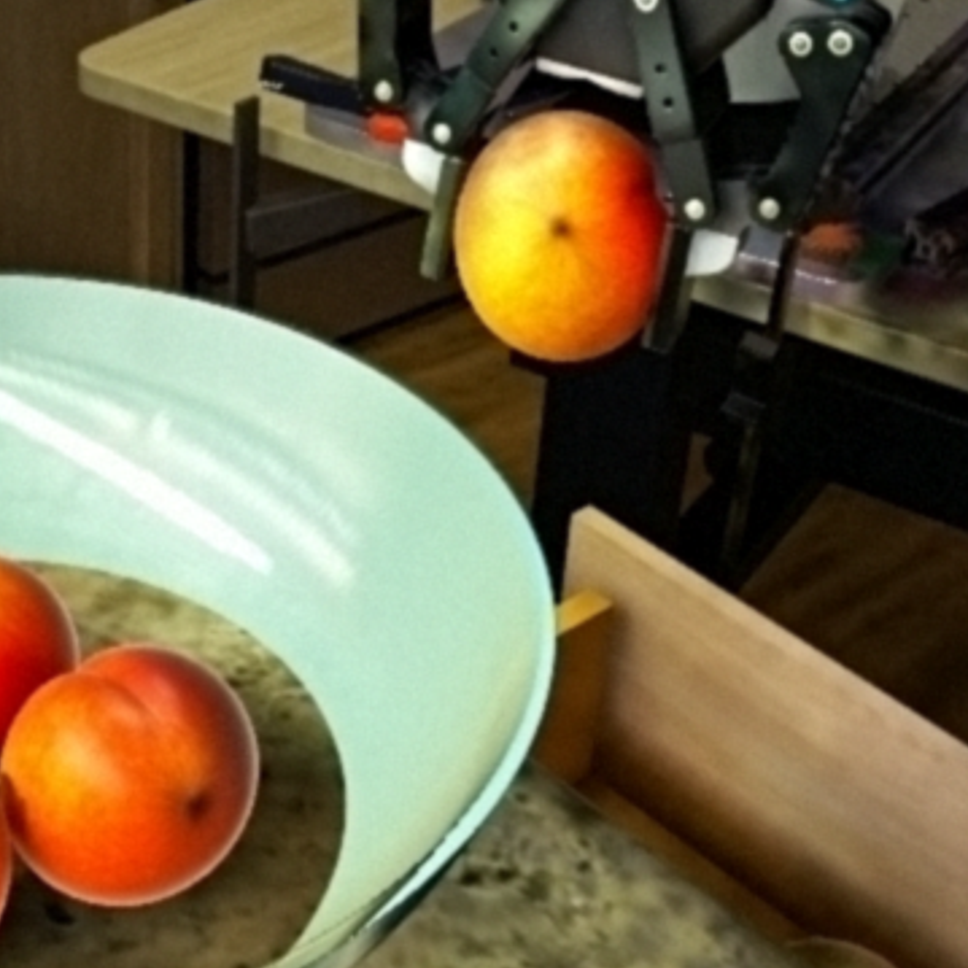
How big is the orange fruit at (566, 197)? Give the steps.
Physical size ≈ 6.7 cm
Edge pixels: (533, 355), (584, 113)
Apparent size = √((584 − 533)² + (355 − 113)²) = 247 px
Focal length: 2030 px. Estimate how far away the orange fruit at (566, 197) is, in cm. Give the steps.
Distance = focal length × physical size / apparent size = 2030 × 6.7 / 247 = 55.1 cm
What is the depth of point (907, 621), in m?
2.188
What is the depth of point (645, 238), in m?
0.539
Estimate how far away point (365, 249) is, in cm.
250.6
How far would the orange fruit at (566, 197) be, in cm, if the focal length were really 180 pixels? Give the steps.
Distance = focal length × physical size / apparent size = 180 × 6.7 / 247 = 4.9 cm
